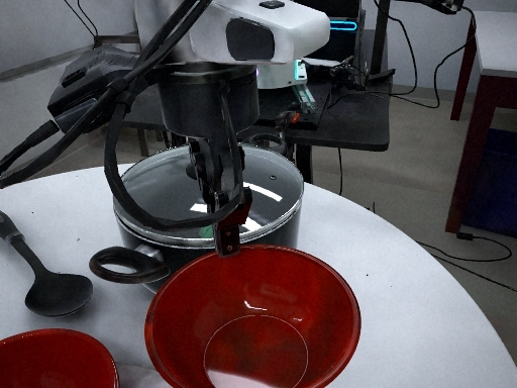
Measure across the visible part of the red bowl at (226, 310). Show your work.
Real span ≈ 16.1 cm
Edges: (146, 316), (360, 316)
Span in pixels = 360 - 146 = 214 px
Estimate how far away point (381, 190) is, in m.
2.200
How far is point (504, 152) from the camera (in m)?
1.927
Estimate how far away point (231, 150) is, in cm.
24.7
